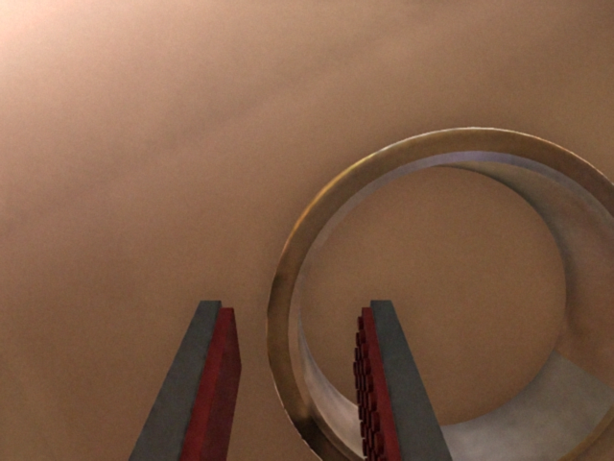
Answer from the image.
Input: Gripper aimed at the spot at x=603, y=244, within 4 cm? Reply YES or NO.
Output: NO
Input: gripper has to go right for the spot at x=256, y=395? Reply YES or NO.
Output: NO
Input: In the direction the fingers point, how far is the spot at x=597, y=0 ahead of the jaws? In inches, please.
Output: 2.0 in along the approach axis.
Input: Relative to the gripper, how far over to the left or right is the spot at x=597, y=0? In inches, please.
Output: Roughly 3.0 in right for the spot at x=597, y=0.
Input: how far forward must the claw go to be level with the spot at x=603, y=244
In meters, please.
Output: Still 0.008 m.
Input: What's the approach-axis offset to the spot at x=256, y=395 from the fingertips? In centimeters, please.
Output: Something like 0.6 cm.
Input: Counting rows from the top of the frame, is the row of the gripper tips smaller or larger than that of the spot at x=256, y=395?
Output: The row number is smaller for the gripper tips.
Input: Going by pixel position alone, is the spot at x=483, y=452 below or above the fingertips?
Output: The spot at x=483, y=452 appears below the fingertips in the picture.
